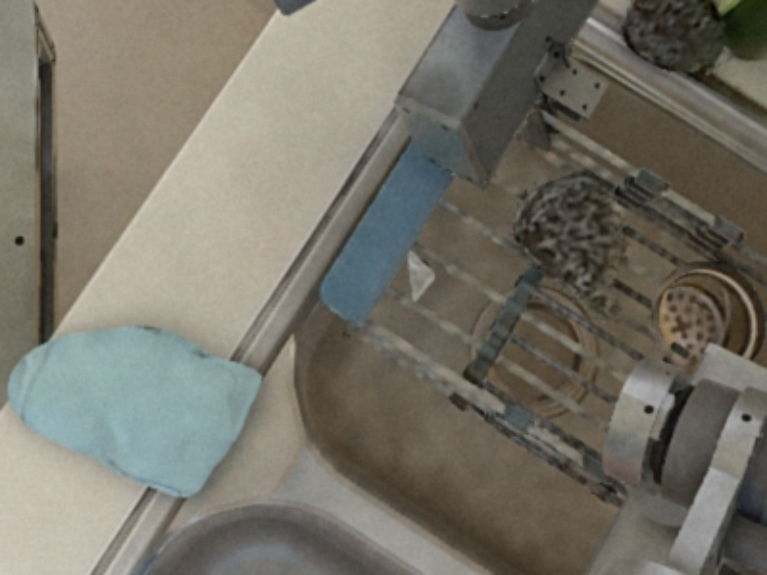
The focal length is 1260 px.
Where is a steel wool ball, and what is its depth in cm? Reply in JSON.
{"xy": [589, 241], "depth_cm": 86.2}
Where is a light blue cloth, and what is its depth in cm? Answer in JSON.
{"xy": [129, 400], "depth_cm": 80.6}
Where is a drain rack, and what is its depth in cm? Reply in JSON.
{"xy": [396, 204], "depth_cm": 80.1}
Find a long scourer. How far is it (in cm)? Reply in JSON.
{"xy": [689, 22], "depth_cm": 89.6}
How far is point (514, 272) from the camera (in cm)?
106.5
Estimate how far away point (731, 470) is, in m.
0.522
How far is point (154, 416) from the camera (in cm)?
80.5
